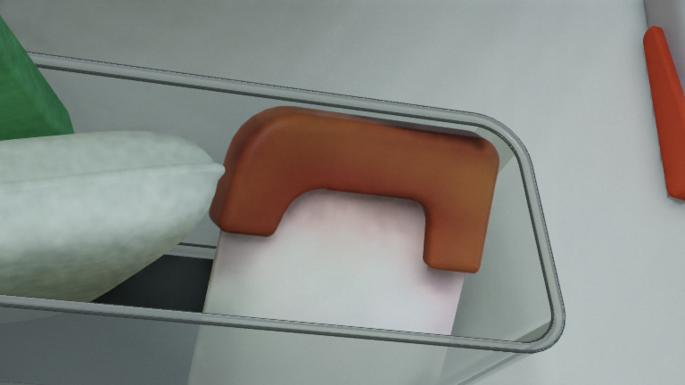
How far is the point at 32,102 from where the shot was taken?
0.526m

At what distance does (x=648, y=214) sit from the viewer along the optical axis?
2.321 feet

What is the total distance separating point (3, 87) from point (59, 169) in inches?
1.26

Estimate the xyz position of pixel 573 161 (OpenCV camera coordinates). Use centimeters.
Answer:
(7.1, -0.9, 70.7)

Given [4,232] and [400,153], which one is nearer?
[4,232]

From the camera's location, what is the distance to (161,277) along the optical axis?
2.016 feet

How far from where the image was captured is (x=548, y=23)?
73.7cm

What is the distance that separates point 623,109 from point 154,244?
0.255 metres

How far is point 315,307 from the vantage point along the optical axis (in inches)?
23.62

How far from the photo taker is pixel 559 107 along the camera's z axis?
0.717m

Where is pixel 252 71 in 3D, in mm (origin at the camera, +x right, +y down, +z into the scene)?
(-26, -35, 674)

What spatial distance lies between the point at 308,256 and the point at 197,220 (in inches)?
3.26

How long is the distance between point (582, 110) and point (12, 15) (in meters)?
0.185

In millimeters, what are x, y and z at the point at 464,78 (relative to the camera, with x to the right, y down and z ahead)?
(37, -35, 707)

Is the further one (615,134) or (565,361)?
(615,134)

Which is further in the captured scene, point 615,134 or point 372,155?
point 615,134

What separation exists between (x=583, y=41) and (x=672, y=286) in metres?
0.091

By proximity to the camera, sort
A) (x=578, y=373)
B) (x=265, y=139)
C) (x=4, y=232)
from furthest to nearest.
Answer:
1. (x=578, y=373)
2. (x=265, y=139)
3. (x=4, y=232)

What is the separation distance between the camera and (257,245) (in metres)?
0.589

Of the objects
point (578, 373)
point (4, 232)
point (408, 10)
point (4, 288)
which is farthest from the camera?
point (408, 10)

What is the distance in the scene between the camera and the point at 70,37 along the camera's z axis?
0.653 metres

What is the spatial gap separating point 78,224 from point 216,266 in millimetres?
96

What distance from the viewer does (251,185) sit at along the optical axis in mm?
577
